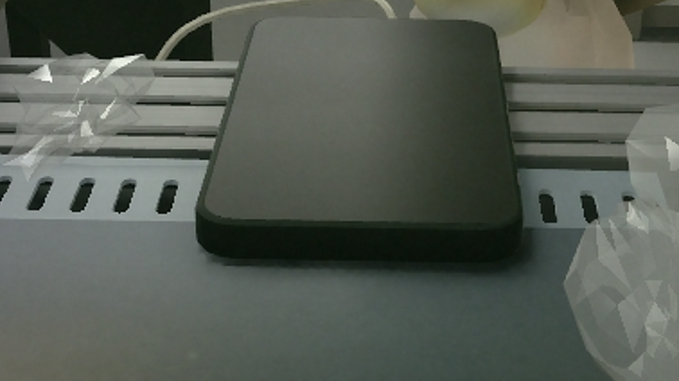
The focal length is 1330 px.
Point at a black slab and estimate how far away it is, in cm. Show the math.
Position in the image: (333, 124)
Edge pixels: (215, 136), (513, 141)
Apparent size = √((513 - 215)² + (141 - 136)²) = 298 px
Real size ≈ 8.1 cm
Distance = focal length × real size / apparent size = 1330 × 8.1 / 298 = 36.2 cm
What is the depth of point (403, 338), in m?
0.300
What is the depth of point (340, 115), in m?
0.377
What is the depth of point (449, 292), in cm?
31.7
